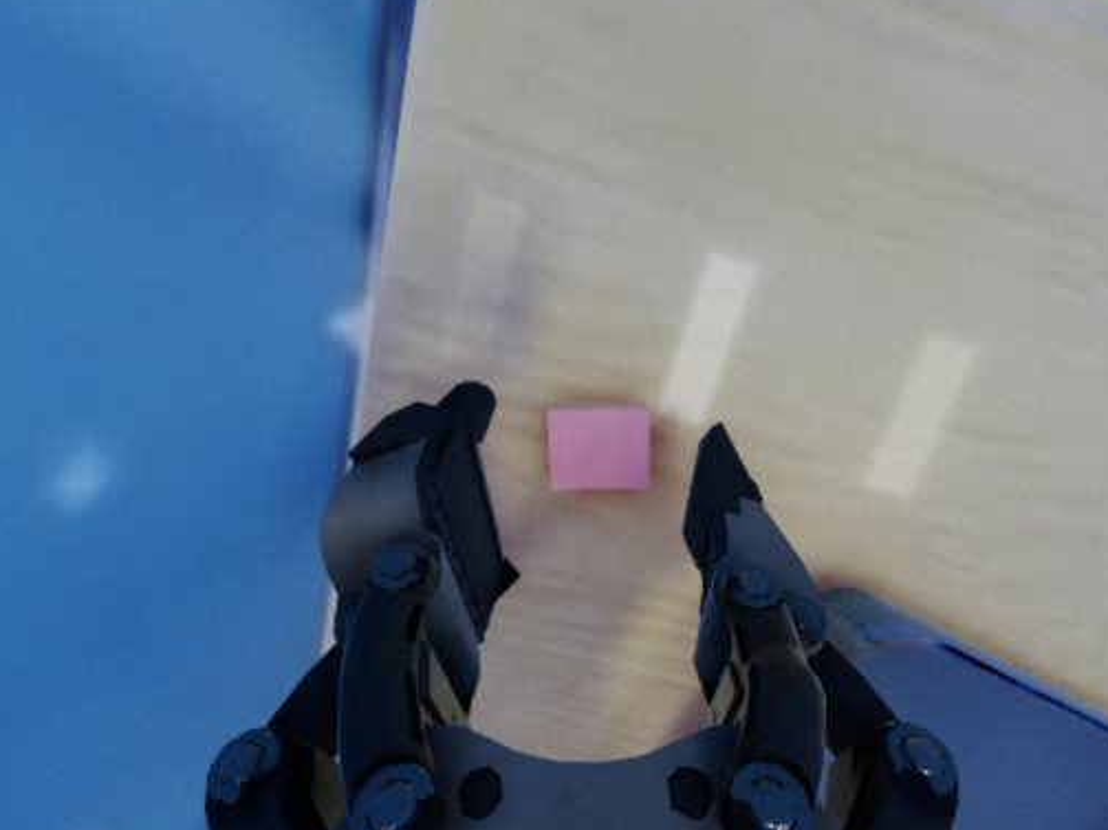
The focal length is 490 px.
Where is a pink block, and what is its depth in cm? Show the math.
Position in the image: (595, 459)
Opposite edges: (548, 445), (649, 445)
Apparent size = 649 - 548 = 101 px
Physical size ≈ 3.0 cm
Distance from the camera = focal length · physical size / apparent size = 490 · 3.0 / 101 = 14.6 cm
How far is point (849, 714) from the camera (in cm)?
7.9
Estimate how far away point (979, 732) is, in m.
0.182
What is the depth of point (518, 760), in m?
0.063
